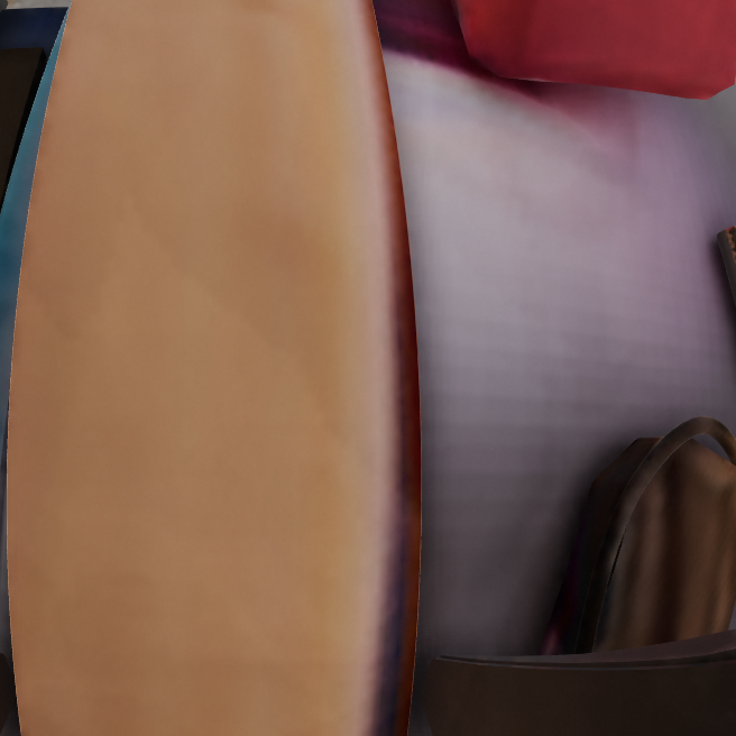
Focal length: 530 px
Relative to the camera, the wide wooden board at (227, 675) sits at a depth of 6.6 centimetres.
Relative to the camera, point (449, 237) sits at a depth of 10.8 centimetres.
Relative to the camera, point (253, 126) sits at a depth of 7.9 centimetres.
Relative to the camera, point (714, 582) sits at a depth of 10.1 centimetres.
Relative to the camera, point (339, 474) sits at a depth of 7.5 centimetres.
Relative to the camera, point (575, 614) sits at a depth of 9.7 centimetres.
